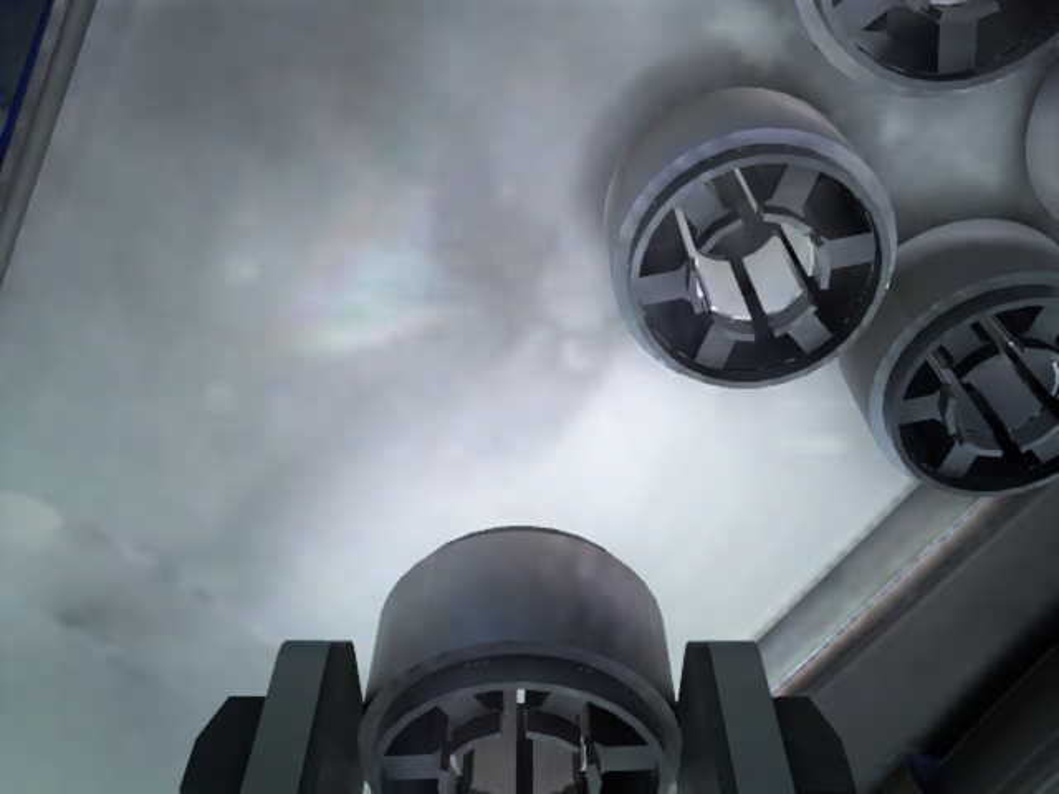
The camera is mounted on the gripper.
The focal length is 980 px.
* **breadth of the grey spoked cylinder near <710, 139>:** 3.5 centimetres.
